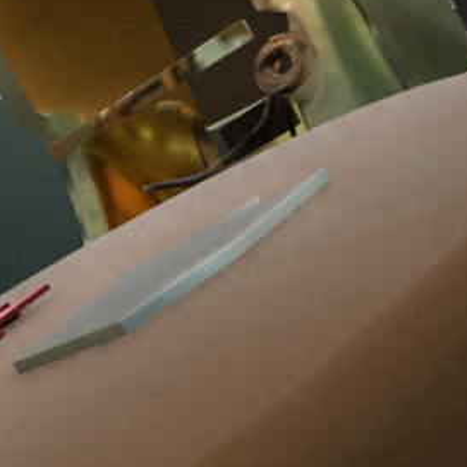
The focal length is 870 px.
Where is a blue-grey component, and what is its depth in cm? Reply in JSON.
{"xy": [194, 265], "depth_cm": 17.5}
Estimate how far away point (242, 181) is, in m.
0.287
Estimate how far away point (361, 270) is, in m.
0.121
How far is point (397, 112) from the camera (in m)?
0.240
